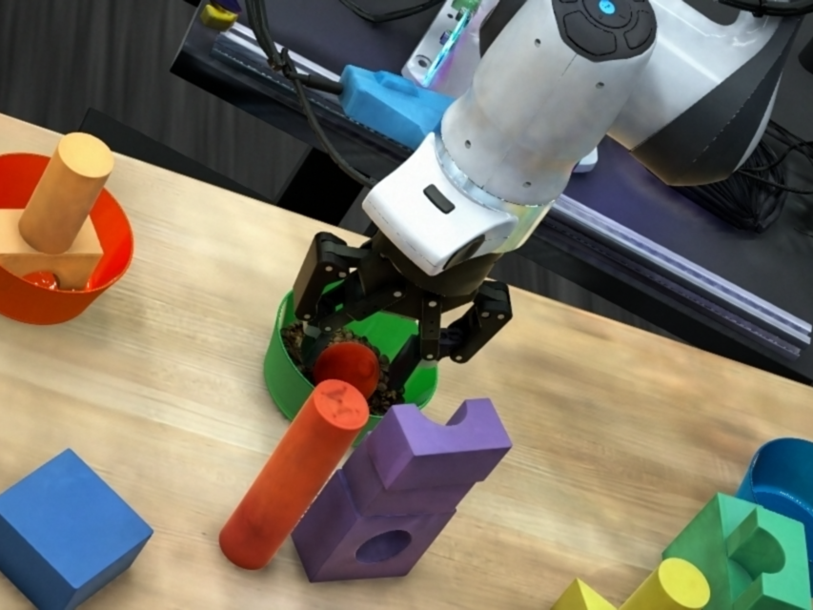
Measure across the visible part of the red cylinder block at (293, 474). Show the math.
Physical size ≈ 3.7 cm
Endpoints: (268, 458), (319, 492)
Size in the image = √((319 − 268)² + (492 − 458)²) = 61 px
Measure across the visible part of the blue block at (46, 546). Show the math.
Physical size ≈ 8.4 cm
Endpoints: (11, 582), (108, 485)
Size in the image = √((108 − 11)² + (582 − 485)²) = 137 px
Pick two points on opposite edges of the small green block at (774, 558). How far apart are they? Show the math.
Physical size ≈ 5.1 cm
Endpoints: (734, 561), (807, 556)
Size in the image = √((807 − 734)² + (561 − 556)²) = 73 px
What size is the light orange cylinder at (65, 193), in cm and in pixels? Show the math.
Physical size ≈ 8.5 cm
Endpoints: (37, 250), (95, 137)
Size in the image = √((95 − 37)² + (250 − 137)²) = 127 px
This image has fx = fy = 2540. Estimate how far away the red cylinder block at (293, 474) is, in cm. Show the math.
Depth = focal length × physical size / size in the image = 2540 × 3.7 / 61 = 154.1 cm
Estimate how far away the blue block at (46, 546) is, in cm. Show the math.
Depth = focal length × physical size / size in the image = 2540 × 8.4 / 137 = 155.7 cm
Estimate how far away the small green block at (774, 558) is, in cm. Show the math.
Depth = focal length × physical size / size in the image = 2540 × 5.1 / 73 = 177.5 cm
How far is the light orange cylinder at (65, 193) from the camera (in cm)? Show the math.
Depth = focal length × physical size / size in the image = 2540 × 8.5 / 127 = 170.0 cm
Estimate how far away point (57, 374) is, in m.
1.641
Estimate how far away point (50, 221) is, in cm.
162.5
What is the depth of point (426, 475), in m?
1.548
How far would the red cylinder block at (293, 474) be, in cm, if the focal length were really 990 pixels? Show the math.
Depth = focal length × physical size / size in the image = 990 × 3.7 / 61 = 60.0 cm
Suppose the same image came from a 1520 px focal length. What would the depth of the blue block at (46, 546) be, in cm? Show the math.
Depth = focal length × physical size / size in the image = 1520 × 8.4 / 137 = 93.2 cm
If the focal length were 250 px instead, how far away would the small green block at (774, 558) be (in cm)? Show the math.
Depth = focal length × physical size / size in the image = 250 × 5.1 / 73 = 17.5 cm
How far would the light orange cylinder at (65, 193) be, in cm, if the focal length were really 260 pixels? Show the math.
Depth = focal length × physical size / size in the image = 260 × 8.5 / 127 = 17.4 cm
